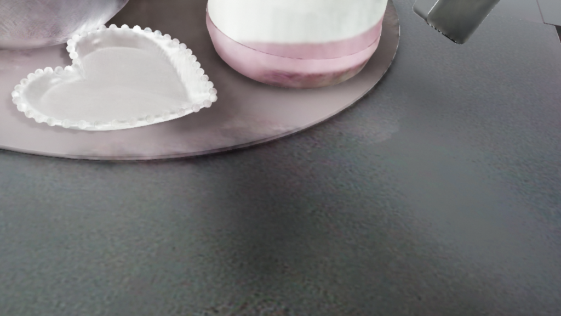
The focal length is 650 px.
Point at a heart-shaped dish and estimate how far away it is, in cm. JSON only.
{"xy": [101, 70], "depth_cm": 36.1}
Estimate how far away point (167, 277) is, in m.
0.26
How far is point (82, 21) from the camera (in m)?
0.36
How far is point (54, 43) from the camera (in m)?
0.38
